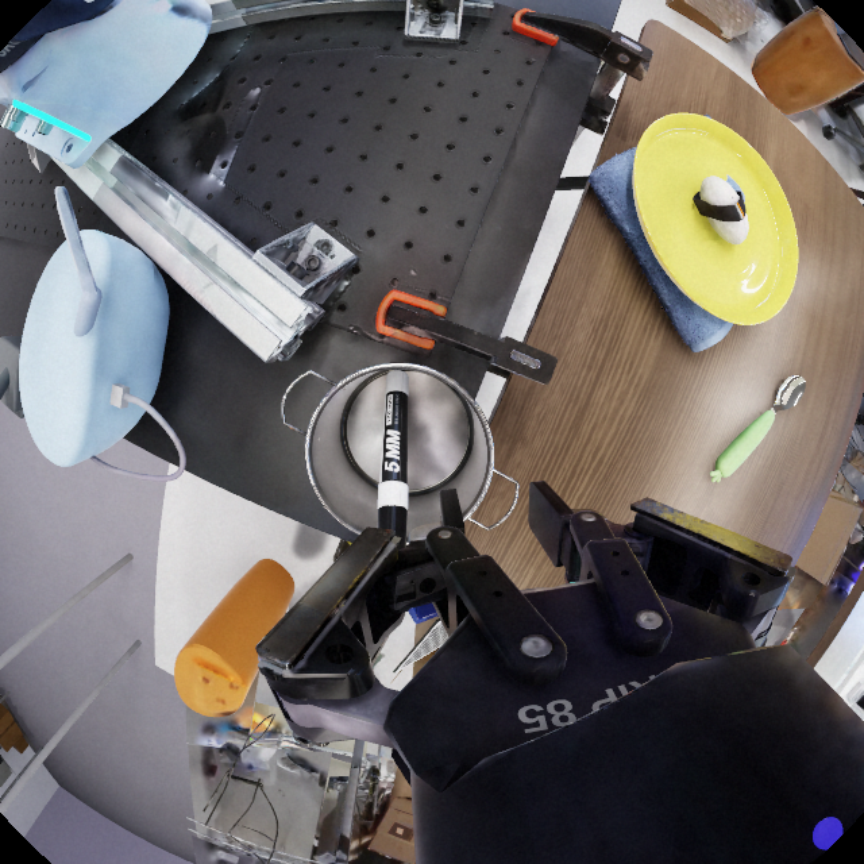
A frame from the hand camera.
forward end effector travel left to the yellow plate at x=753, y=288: 98 millimetres.
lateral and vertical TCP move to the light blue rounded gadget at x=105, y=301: Left: 202 millimetres and up: 101 millimetres.
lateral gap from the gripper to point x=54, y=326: Left: 237 millimetres.
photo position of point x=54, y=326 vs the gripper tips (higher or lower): Higher.
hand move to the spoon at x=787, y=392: Right: 332 millimetres, up: 40 millimetres and forward: 108 millimetres.
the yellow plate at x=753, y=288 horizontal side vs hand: Right.
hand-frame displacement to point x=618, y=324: Right: 127 millimetres, up: 83 millimetres and forward: 129 millimetres.
